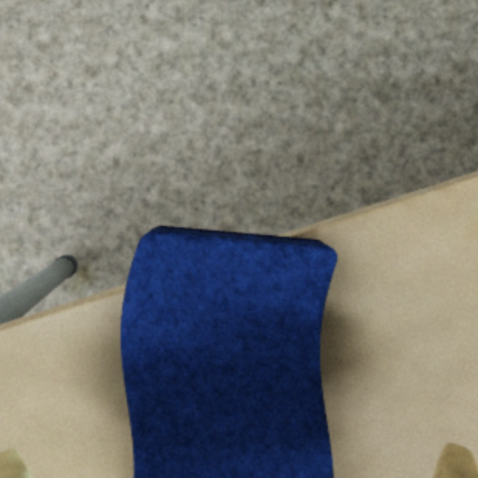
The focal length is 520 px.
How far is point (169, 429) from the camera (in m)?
0.167
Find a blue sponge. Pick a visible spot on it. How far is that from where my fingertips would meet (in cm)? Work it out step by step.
Where the fingertips would meet: at (230, 433), depth ≈ 14.6 cm
Blue sponge: at (217, 367), depth ≈ 16.7 cm
Ahead = object depth − fingertip depth = 16.7 − 14.6 = 2.1 cm
Right of the fingertips ≈ -0.4 cm
Down from the fingertips ≈ -1.0 cm
Distance = √(ahead² + right² + down²) = √(2.1² + (-0.4)² + (-1.0)²) = 2.4 cm
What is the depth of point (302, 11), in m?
0.644
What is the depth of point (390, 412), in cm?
18.9
